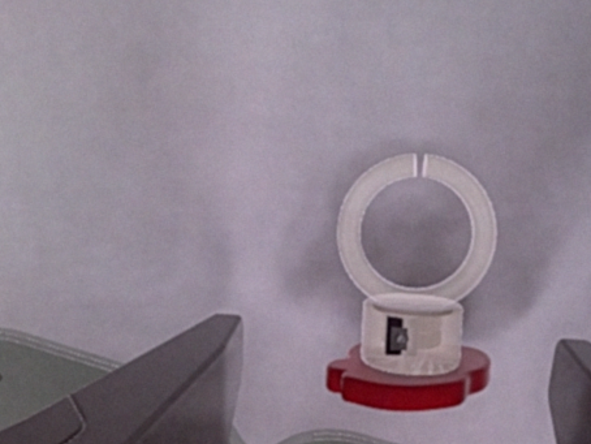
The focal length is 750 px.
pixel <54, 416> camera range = 7.5 centimeters
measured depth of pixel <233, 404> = 10.7 centimeters
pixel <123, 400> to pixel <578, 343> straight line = 6.3 centimeters
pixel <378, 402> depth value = 9.8 centimeters
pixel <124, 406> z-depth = 7.7 centimeters
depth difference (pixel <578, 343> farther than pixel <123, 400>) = 2.5 centimeters
